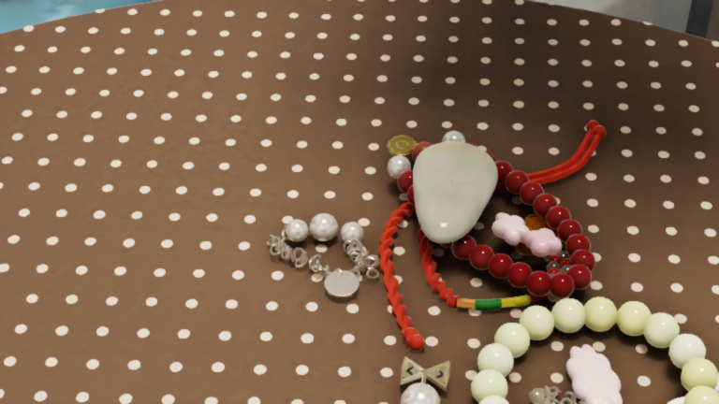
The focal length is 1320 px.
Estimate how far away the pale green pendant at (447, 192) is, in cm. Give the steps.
True span ≈ 2.5 cm
Edges: (413, 192), (493, 192)
Span in pixels = 493 - 413 = 80 px
Distance from the camera = focal length · true span / span in pixels = 1320 · 2.5 / 80 = 41.2 cm
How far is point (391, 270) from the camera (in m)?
0.406
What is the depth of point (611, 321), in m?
0.386
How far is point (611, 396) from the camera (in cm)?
36.9
